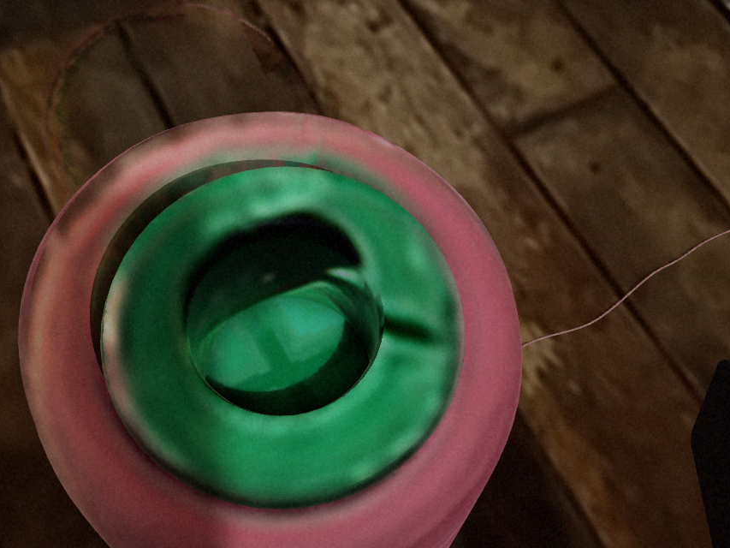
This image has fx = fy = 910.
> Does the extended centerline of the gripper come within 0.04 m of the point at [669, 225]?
No.
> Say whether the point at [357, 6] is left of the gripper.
No.
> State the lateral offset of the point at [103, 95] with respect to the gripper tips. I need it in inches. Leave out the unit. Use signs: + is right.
-1.9
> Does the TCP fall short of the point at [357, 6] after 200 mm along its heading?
No.
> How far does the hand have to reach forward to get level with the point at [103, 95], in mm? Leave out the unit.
131
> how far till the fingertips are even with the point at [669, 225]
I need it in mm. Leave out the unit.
96
